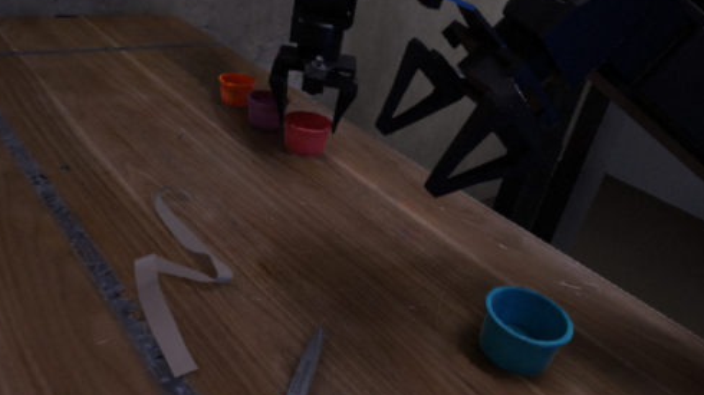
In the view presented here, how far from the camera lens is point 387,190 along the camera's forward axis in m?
0.734

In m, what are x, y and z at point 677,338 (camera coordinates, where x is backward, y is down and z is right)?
(-0.575, 0.138, 0.319)

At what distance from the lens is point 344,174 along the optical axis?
751mm

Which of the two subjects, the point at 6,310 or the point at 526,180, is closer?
the point at 6,310

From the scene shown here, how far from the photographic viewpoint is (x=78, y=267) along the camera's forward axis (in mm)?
497

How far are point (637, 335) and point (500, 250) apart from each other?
0.158 metres

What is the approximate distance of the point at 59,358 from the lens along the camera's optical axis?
0.409 m

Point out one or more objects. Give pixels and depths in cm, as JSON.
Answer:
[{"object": "pale strip", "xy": [164, 325], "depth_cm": 45.4}, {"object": "orange cup", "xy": [233, 92], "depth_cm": 87.0}, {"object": "teal cup", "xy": [513, 318], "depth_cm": 53.0}, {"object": "pink cup", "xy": [299, 135], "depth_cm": 75.9}]

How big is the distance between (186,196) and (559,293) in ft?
1.370

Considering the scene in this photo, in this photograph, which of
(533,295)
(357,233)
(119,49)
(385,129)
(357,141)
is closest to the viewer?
(385,129)

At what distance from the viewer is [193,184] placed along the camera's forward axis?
65.8 cm

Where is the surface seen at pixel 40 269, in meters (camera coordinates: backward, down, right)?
(-0.486, 0.063, -0.273)

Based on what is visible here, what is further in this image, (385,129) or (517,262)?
(517,262)

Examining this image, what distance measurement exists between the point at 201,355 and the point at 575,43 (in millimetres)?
354

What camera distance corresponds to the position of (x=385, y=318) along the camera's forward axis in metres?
0.518

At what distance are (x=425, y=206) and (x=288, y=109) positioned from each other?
0.319 meters

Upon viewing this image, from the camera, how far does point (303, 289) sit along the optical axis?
53.1 centimetres

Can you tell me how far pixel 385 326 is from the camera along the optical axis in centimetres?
50.7
